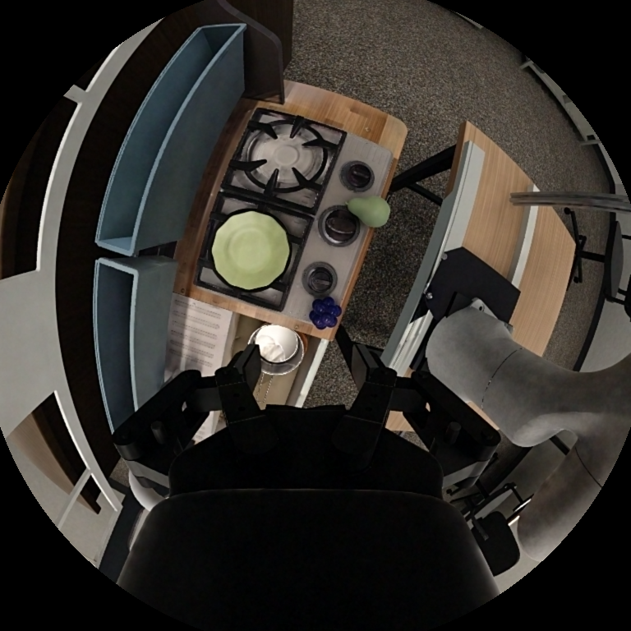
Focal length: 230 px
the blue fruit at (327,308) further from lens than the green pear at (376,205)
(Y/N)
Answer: Y
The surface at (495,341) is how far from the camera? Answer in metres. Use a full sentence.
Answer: The depth of the surface at (495,341) is 0.251 metres.
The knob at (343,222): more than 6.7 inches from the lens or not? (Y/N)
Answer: Y
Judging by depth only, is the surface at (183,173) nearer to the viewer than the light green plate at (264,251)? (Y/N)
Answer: Y
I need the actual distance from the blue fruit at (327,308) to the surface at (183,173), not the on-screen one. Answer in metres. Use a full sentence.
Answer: The 3D distance between the blue fruit at (327,308) and the surface at (183,173) comes to 0.238 metres.
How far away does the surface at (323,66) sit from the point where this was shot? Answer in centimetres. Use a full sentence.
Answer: The depth of the surface at (323,66) is 56.9 centimetres.
